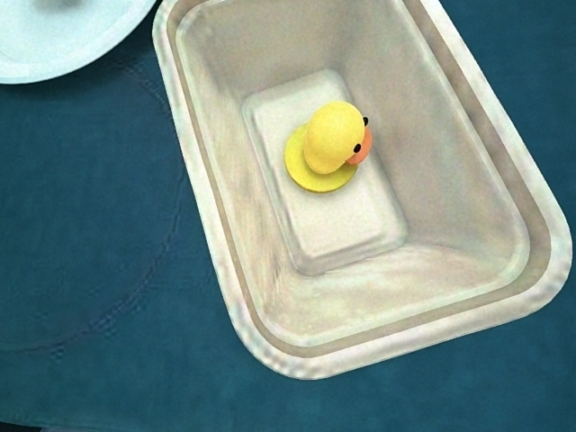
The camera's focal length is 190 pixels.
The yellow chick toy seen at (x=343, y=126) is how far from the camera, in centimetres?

9

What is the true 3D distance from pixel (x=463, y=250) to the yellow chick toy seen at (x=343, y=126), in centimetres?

8

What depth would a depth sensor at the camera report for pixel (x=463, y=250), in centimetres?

9

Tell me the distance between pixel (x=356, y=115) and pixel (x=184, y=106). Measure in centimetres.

8

